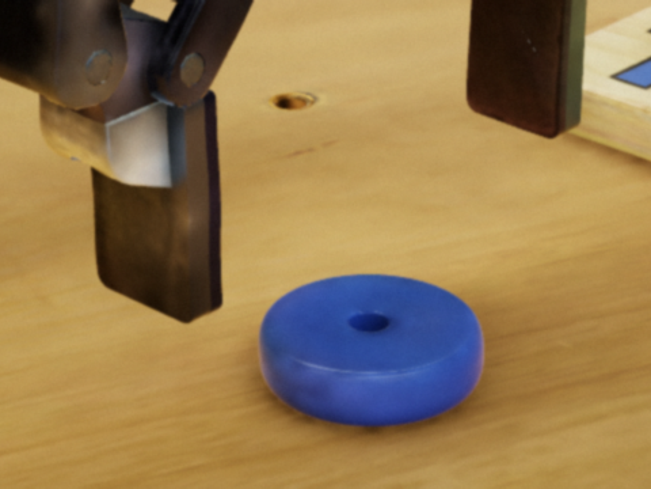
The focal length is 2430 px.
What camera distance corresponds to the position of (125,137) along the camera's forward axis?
1.165 feet

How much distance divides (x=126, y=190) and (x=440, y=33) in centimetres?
19.9

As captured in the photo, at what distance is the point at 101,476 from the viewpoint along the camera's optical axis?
15.33 inches

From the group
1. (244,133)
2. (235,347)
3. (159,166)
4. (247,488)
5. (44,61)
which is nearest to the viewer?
(44,61)

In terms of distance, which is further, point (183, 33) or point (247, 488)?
point (247, 488)

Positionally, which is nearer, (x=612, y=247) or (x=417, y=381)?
(x=417, y=381)

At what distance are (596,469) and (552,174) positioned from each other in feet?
0.369

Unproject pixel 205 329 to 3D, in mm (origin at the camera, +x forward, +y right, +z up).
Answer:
(433, -21, -15)

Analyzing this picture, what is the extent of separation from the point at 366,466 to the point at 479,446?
20mm

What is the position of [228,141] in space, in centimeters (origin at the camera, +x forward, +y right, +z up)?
(50.6, -2.0, 2.1)

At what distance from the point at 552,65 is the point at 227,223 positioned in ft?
0.256

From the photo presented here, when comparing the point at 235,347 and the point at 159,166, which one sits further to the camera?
the point at 235,347

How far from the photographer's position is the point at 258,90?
0.530 metres

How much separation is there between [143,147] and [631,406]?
0.335ft

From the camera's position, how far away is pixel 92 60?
33.7 centimetres

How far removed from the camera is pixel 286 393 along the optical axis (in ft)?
1.324

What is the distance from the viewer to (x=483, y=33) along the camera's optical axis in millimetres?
437

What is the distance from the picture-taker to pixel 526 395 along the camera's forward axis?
412 mm

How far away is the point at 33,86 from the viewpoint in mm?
337

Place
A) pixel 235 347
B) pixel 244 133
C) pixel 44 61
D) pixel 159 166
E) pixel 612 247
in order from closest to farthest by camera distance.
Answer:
pixel 44 61
pixel 159 166
pixel 235 347
pixel 612 247
pixel 244 133

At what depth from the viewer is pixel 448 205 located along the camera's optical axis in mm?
479

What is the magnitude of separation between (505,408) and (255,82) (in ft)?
0.486

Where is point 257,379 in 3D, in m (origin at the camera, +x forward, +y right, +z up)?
(0.417, -0.012, -0.023)
